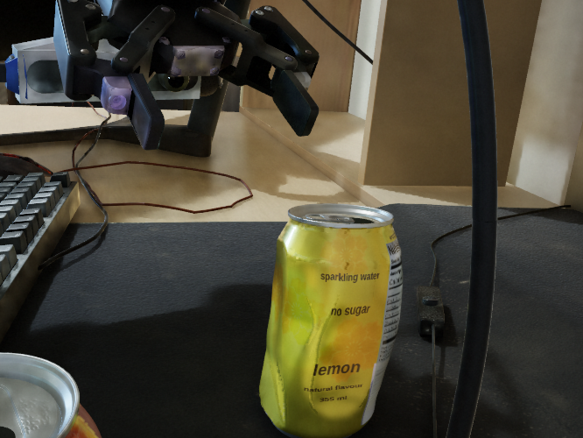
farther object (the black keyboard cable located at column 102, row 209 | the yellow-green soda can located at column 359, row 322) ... the black keyboard cable
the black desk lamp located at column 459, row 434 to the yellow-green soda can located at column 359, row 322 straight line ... 12 cm
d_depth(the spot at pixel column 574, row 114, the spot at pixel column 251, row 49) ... 45 cm
